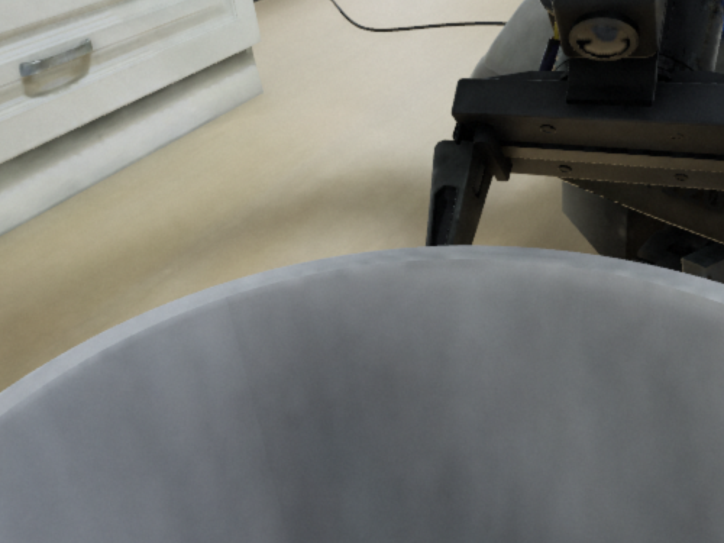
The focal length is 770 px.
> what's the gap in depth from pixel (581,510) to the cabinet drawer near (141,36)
The cabinet drawer near (141,36) sits 777 millimeters further back.
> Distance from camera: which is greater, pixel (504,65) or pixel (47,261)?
Pixel (47,261) is the farther one.
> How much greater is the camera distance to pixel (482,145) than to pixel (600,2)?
By about 59 millimeters.
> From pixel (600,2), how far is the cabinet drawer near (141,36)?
That's roughly 908 millimeters.
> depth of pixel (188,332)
Roughly 213 millimeters from the viewpoint.
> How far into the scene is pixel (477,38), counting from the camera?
Depth: 1419 millimeters.
